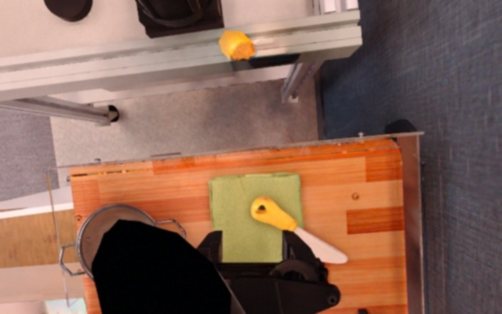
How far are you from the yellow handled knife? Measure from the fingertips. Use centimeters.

6.6 centimetres

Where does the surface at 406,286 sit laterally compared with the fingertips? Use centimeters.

right by 18.3 centimetres

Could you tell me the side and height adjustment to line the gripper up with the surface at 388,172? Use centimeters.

right by 15.7 centimetres / up by 5.1 centimetres

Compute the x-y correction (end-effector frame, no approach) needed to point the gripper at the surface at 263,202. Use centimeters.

right by 1.2 centimetres / up by 2.1 centimetres

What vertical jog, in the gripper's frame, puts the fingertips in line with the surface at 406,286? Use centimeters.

down by 8.6 centimetres

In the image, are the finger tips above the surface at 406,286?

yes

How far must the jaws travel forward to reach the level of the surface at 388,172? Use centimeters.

6.9 centimetres

